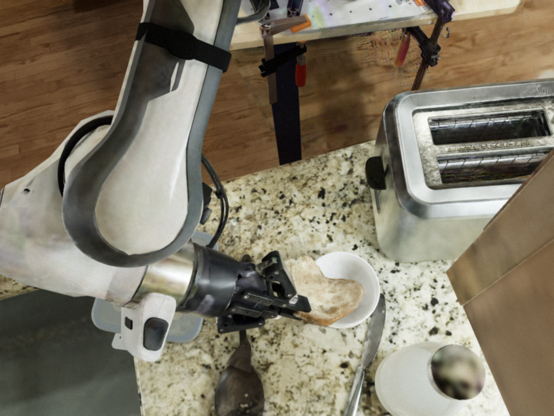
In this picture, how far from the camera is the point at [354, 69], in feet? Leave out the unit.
6.6
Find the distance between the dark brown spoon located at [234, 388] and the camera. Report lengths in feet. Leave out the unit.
2.2
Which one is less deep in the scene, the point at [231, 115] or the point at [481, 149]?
point at [481, 149]
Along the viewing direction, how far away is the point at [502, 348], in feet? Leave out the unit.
0.7
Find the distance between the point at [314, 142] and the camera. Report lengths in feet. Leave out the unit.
6.2
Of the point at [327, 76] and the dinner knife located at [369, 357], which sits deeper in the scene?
point at [327, 76]
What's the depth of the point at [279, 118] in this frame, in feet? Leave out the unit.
4.3
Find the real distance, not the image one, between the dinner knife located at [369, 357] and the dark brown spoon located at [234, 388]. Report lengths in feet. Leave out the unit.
0.6
